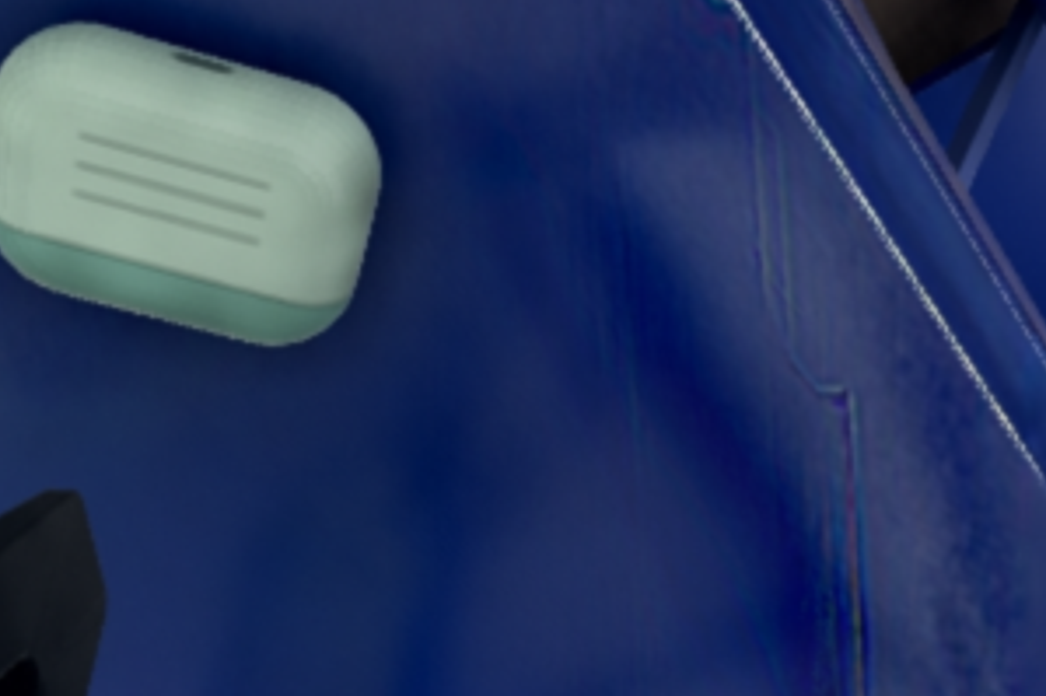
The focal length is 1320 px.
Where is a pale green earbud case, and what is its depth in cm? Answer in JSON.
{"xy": [138, 229], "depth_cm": 20.7}
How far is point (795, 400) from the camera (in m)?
0.245
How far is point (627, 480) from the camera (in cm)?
25.7
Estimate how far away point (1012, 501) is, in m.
0.257
